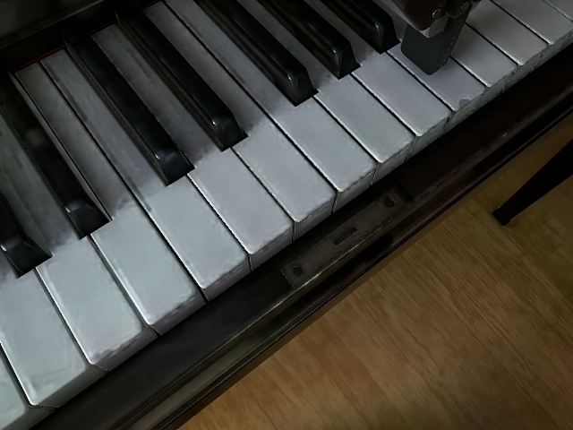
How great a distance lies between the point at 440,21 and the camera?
0.631ft

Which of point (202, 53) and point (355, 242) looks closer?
point (355, 242)

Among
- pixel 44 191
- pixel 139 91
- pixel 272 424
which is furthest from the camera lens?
pixel 272 424

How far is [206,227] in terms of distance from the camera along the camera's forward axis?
19.4cm

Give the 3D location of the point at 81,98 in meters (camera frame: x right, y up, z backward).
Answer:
(-0.097, 0.056, -0.222)

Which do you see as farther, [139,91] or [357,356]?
[357,356]

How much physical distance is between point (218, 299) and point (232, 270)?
1.7 centimetres

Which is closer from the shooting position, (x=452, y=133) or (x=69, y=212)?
(x=69, y=212)

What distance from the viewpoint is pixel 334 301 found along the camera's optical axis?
0.243m

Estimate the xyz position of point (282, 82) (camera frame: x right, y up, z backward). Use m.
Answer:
(-0.002, 0.063, -0.222)

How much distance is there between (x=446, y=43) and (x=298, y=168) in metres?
0.085

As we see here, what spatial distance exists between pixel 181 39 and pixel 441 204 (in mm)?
158

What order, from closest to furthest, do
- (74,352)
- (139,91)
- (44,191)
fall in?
(74,352) → (44,191) → (139,91)

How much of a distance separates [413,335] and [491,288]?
0.199 metres

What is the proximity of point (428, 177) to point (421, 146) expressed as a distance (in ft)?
0.058

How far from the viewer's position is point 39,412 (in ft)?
0.576

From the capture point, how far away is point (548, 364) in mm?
913

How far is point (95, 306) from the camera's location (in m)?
0.179

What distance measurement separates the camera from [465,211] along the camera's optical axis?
1035 mm

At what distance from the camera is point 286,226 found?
19.4 centimetres

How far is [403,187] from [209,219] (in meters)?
0.093

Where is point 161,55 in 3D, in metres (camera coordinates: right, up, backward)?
(-0.059, 0.075, -0.219)

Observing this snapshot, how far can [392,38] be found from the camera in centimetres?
23.6
